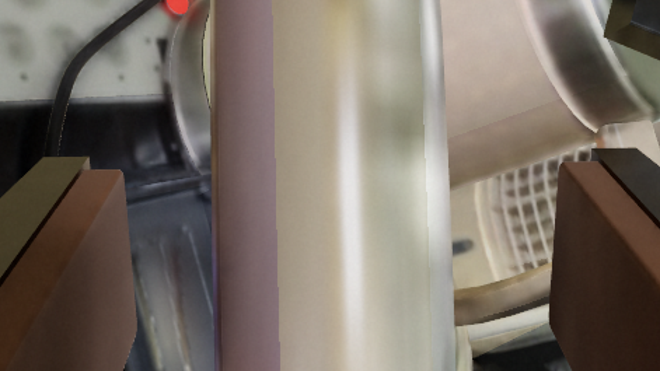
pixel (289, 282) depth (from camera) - 7.4 centimetres
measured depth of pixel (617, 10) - 11.0 centimetres
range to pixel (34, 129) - 45.4 centimetres
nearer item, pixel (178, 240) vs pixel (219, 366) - pixel (219, 366)
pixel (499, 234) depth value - 155.5 centimetres
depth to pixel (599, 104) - 42.8 centimetres
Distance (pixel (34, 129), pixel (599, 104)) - 25.7 centimetres
